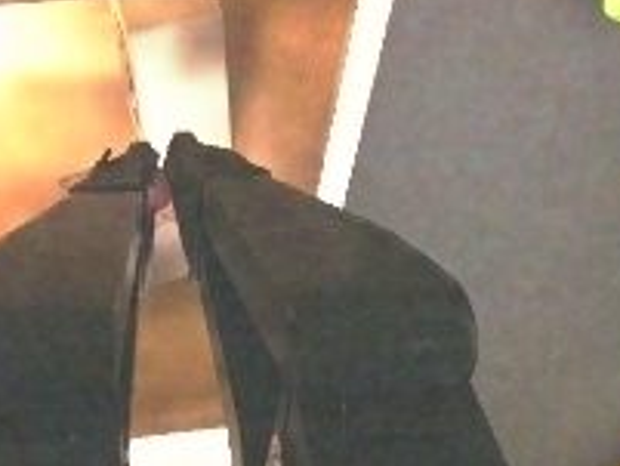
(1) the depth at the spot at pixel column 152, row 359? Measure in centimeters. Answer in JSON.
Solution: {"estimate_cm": 19.1}
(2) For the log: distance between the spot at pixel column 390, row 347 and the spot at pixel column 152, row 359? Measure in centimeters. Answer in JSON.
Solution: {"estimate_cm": 12.5}
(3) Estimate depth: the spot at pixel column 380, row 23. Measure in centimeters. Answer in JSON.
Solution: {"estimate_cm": 11.8}
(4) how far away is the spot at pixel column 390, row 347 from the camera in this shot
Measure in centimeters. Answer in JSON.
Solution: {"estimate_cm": 7.9}
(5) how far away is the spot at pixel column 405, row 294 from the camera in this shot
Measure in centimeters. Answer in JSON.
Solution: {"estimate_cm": 8.2}
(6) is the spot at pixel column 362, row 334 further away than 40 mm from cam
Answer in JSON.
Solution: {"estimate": true}
